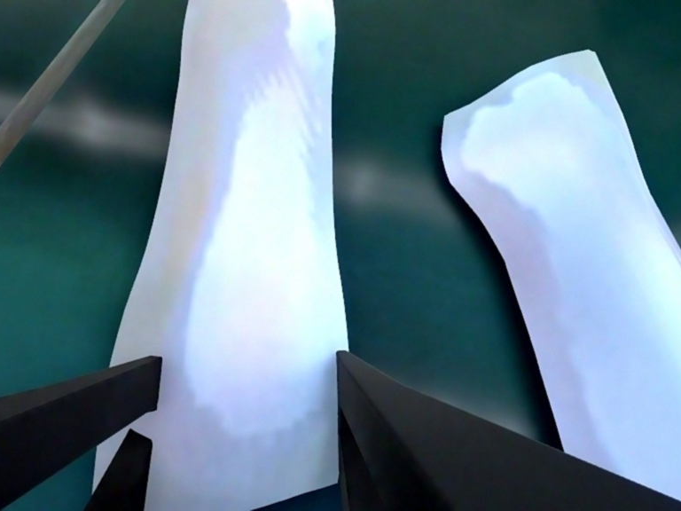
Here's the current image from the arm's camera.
Camera-to-point (192,402) range? No need to be exact.
3 inches, roughly.

Please report the distance between the lens and point (332,408). No need to be exact.
The depth is 3 inches.

Ranking point (294,161) and point (129,388) by distance from the camera, which comes out farther?
Probably point (294,161).

